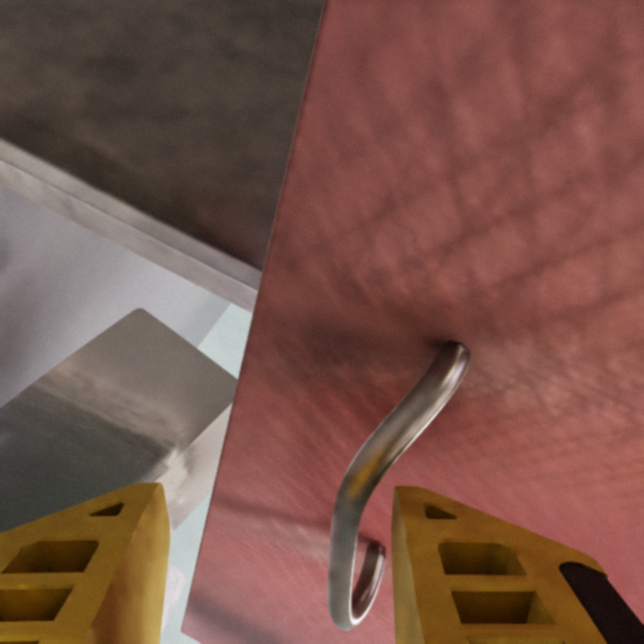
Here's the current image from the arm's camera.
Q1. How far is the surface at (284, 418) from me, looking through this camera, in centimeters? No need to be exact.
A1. 15

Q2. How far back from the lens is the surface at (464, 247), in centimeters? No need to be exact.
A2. 10

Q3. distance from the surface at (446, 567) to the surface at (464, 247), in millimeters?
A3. 47

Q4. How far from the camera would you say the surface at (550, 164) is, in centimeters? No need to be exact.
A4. 8

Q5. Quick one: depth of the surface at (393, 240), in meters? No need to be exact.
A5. 0.10

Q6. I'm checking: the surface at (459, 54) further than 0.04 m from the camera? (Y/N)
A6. Y.

